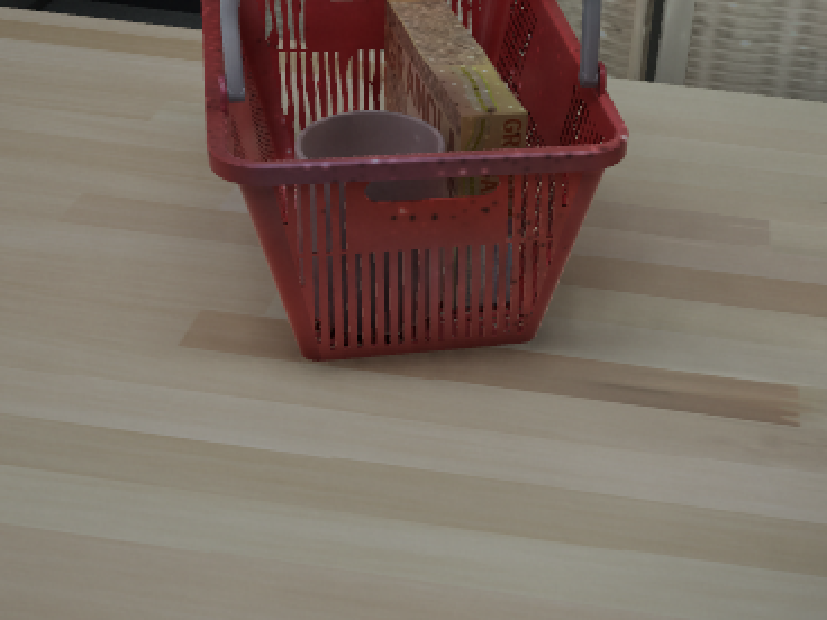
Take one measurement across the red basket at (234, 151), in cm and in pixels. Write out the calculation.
Real span ≈ 19.9 cm
Edges: (204, 117), (613, 103)
Span in pixels = √((613 - 204)² + (117 - 103)²) = 409 px
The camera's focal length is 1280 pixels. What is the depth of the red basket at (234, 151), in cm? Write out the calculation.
Distance = focal length × real span / span in pixels = 1280 × 19.9 / 409 = 62.3 cm
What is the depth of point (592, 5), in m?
0.632
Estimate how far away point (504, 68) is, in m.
0.818
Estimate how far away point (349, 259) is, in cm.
62.3
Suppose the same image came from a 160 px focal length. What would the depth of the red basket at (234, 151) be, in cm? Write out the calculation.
Distance = focal length × real span / span in pixels = 160 × 19.9 / 409 = 7.8 cm
